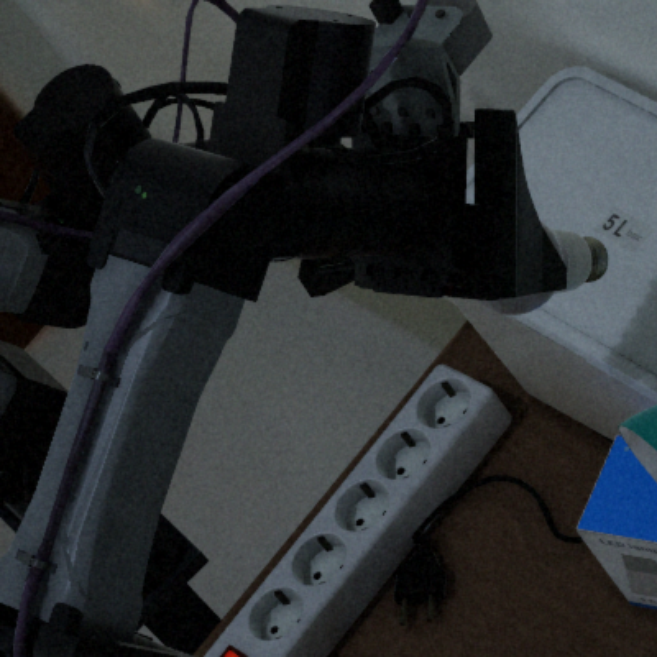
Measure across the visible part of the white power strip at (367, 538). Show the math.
Real size ≈ 6.2 cm
Endpoints: (325, 504), (399, 563)
Size in pixels = √((399 − 325)² + (563 − 504)²) = 95 px
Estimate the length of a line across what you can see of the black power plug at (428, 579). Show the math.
Real size ≈ 3.3 cm
Endpoints: (396, 579), (446, 579)
Size in pixels = 446 − 396 = 50 px
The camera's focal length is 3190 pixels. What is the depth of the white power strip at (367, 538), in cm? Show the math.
Distance from the camera = focal length × real size / size in pixels = 3190 × 6.2 / 95 = 208.2 cm
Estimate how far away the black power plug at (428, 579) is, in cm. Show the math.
Distance from the camera = focal length × real size / size in pixels = 3190 × 3.3 / 50 = 210.5 cm
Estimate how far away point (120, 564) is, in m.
1.559
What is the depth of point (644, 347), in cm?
188.5
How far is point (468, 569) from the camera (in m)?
2.054
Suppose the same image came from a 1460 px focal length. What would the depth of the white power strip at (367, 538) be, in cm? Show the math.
Distance from the camera = focal length × real size / size in pixels = 1460 × 6.2 / 95 = 95.3 cm
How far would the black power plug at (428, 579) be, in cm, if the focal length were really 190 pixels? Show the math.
Distance from the camera = focal length × real size / size in pixels = 190 × 3.3 / 50 = 12.5 cm
